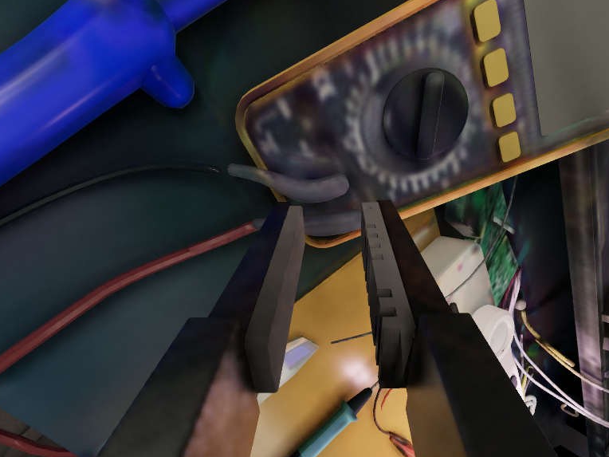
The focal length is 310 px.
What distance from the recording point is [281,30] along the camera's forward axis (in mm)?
171

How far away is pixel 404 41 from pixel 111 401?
0.207 m

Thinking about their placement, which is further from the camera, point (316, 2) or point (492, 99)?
point (316, 2)

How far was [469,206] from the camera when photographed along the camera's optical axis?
236 mm

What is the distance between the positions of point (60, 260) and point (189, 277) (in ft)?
0.165

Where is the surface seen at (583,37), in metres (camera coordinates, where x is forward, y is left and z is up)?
(0.112, -0.107, 0.073)

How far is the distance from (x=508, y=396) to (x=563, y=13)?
150 mm

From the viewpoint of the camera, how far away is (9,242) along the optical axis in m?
0.133

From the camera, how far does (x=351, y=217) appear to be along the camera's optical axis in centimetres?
14.5

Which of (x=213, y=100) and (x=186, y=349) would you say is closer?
(x=186, y=349)

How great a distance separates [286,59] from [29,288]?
15.8 centimetres

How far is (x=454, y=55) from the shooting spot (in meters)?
0.122

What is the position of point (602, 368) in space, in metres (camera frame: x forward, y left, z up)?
(0.253, -0.281, -0.131)

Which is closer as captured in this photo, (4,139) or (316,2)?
(4,139)

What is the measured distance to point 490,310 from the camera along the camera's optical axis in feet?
0.713

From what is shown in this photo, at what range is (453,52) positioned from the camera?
0.121 meters

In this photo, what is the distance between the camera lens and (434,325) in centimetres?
3.2
